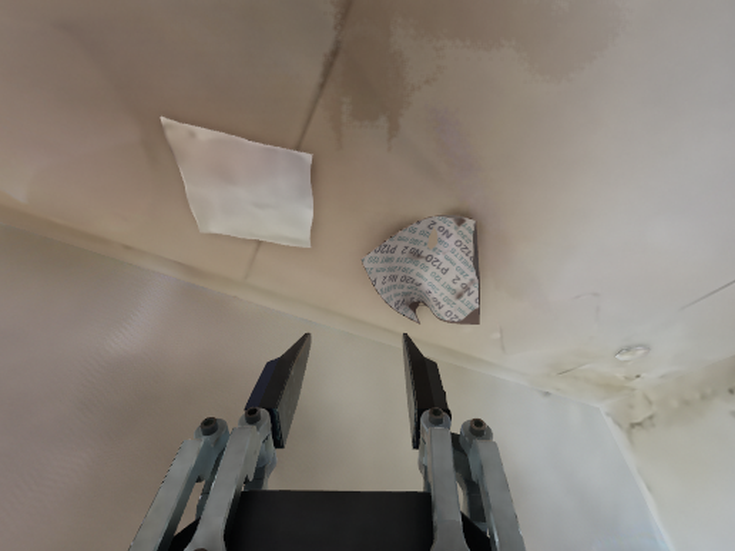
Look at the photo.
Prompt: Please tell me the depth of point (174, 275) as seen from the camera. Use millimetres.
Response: Around 306 millimetres.

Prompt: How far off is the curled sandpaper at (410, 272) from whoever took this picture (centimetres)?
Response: About 29.1 centimetres.

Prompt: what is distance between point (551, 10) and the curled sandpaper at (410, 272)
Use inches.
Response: About 7.5 inches apart.

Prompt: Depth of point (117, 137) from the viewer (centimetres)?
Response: Around 21.6 centimetres.

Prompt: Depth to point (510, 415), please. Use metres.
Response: Around 0.401 metres.

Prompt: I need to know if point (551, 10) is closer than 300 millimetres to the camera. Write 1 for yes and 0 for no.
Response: 1

